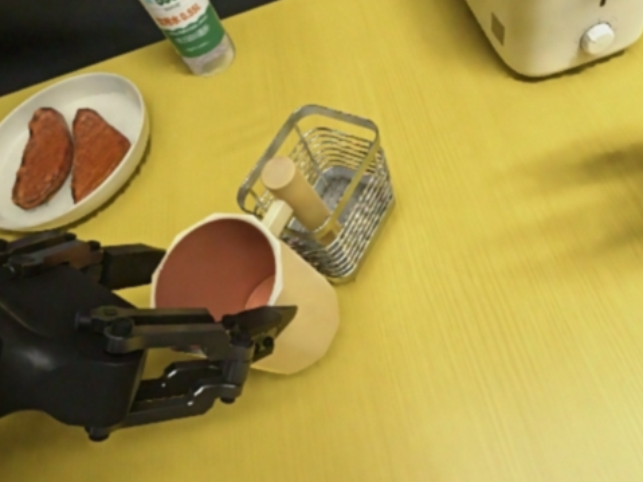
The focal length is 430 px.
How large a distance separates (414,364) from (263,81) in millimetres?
367

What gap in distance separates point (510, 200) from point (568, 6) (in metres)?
0.164

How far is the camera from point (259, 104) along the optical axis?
500 millimetres

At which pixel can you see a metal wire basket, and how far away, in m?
(349, 258), 0.335 m

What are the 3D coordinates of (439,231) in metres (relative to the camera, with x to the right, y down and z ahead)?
(0.103, -0.009, 0.368)

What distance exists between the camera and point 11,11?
62.0 cm

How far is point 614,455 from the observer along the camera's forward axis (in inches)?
10.51

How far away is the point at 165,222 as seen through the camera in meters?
0.461

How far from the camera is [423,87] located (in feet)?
1.451

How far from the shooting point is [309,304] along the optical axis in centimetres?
26.3

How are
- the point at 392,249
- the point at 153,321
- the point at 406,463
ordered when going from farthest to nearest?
the point at 392,249, the point at 406,463, the point at 153,321

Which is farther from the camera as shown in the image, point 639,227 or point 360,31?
point 360,31

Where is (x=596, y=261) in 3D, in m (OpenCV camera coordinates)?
(0.213, 0.015, 0.319)

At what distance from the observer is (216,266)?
29.7 centimetres

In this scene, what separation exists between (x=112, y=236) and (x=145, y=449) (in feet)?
0.709

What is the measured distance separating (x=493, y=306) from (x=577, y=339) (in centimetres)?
6.1

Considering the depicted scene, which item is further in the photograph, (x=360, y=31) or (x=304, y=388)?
(x=360, y=31)

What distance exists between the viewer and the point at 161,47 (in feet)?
1.977
